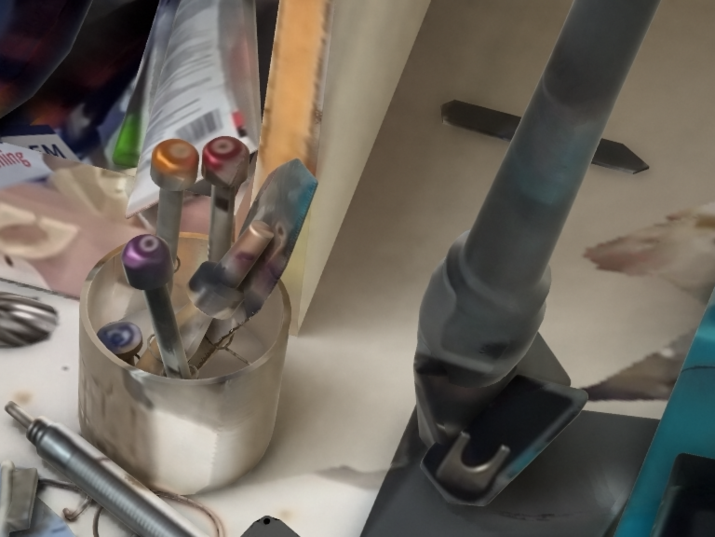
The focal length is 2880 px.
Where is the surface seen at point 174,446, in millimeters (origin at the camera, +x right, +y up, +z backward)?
(-74, -72, -1164)

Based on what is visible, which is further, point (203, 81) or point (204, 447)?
point (203, 81)

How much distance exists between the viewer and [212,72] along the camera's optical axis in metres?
1.264

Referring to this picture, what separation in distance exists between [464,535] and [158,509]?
0.124 meters

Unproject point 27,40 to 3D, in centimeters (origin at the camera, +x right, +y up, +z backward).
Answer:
(-14.4, 9.9, -125.3)

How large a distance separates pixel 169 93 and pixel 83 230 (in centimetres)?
7.2

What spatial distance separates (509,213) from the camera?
103.7cm

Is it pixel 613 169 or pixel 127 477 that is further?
pixel 613 169

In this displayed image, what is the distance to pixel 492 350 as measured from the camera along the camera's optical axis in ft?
3.589

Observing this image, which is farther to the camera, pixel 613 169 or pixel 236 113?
pixel 613 169

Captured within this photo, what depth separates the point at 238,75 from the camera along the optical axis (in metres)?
1.260

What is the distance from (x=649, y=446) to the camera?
1.213 meters

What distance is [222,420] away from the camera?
1.159 metres

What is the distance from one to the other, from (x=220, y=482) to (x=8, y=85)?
8.05 inches

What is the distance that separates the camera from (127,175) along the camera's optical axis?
1.235 meters

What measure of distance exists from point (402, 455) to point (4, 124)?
24.0cm

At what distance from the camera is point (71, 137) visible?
4.180 feet
